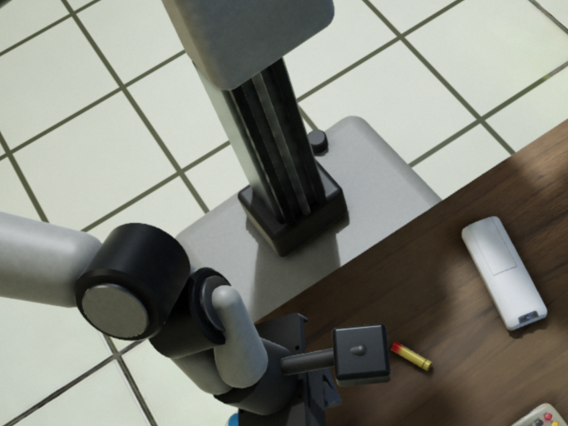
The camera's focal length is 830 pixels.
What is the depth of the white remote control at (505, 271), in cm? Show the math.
True size ≈ 4.5 cm
Edge pixels: (484, 282), (522, 263)
Apparent size = √((522 - 484)² + (282 - 263)²) = 42 px
Depth = focal length · true size / apparent size = 830 · 4.5 / 42 = 88.9 cm
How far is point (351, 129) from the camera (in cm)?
165.7
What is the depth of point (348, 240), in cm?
153.9
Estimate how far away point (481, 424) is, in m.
0.814
